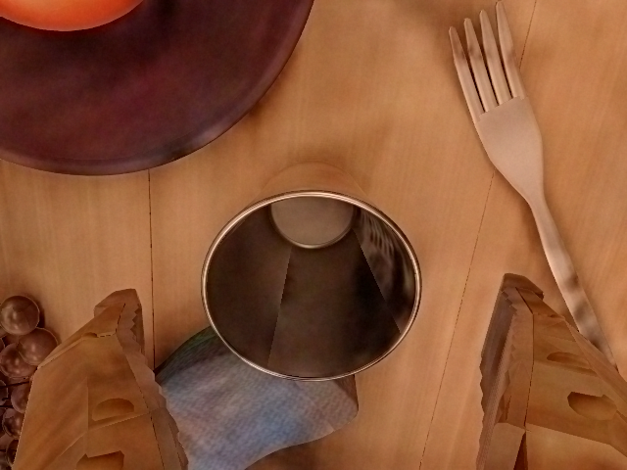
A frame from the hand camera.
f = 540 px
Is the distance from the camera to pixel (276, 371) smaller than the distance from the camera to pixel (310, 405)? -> yes
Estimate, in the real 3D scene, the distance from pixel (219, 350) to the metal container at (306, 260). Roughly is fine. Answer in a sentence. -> The distance from pixel (219, 350) to the metal container at (306, 260) is 6cm.
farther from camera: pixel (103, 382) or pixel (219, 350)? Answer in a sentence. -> Measured from the camera, the farther of pixel (103, 382) and pixel (219, 350) is pixel (219, 350).
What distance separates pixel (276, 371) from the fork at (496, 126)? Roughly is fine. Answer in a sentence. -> In the real scene, pixel (276, 371) and the fork at (496, 126) are separated by 13cm, point to point.
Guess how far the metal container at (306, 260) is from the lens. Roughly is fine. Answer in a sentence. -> The z-distance from the camera to the metal container at (306, 260) is 24cm.
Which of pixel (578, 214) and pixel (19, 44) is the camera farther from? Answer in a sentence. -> Comparing pixel (578, 214) with pixel (19, 44), the object at greater depth is pixel (578, 214).
